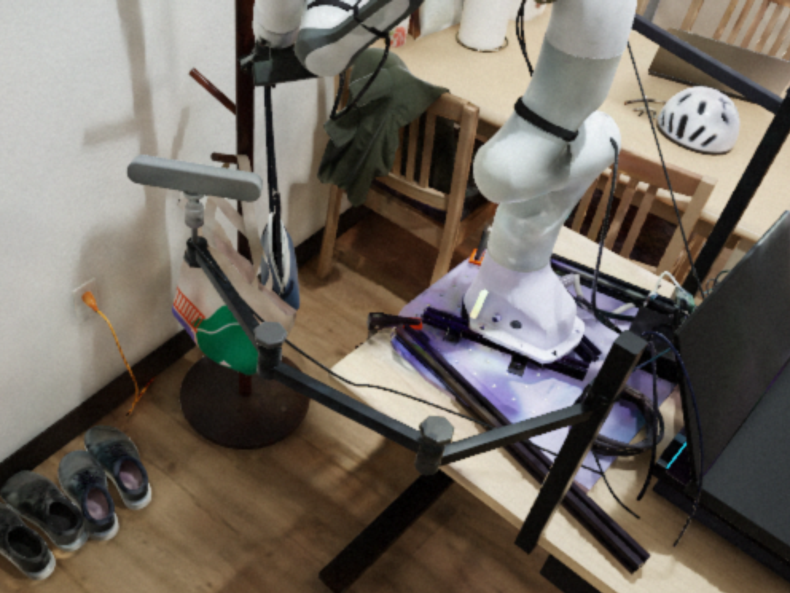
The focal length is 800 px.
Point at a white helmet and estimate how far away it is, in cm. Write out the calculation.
Location: (700, 125)
Edges: (662, 106), (738, 132)
Span in the image = sqrt((738 - 662)^2 + (132 - 106)^2) = 80 px
Physical span ≈ 19.8 cm
Distance from the camera = focal length * physical span / span in the image = 800 * 19.8 / 80 = 198.0 cm
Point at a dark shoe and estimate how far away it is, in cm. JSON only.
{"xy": [66, 522], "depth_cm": 209.8}
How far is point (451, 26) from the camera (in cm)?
251.0
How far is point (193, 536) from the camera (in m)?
2.113
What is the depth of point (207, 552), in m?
2.083
